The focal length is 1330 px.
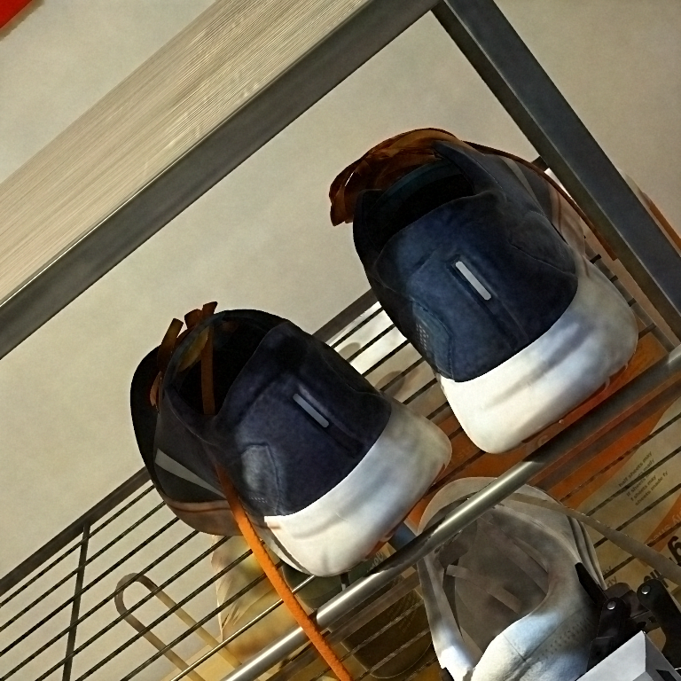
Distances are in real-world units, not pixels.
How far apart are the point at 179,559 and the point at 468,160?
992mm

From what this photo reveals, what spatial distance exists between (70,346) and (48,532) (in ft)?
0.747

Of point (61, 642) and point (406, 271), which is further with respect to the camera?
point (61, 642)

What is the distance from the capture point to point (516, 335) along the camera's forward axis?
565mm

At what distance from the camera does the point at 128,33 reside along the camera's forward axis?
129.5 cm

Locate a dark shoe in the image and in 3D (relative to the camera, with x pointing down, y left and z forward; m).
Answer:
(220,457), at (0.056, 0.057, 0.628)

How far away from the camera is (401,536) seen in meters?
1.317

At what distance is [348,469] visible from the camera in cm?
59.5

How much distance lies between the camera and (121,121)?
0.695m

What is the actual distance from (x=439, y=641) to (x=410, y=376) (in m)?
0.351

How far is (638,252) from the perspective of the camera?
56.0cm

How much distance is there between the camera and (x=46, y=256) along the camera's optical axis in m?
0.553

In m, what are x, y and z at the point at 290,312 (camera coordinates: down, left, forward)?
(-0.030, 0.054, 1.428)

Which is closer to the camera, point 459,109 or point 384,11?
point 384,11

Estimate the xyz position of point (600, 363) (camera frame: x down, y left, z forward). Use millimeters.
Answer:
(10, -112, 570)

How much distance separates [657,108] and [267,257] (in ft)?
1.442

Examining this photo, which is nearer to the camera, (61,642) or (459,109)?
(459,109)

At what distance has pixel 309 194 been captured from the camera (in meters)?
1.382
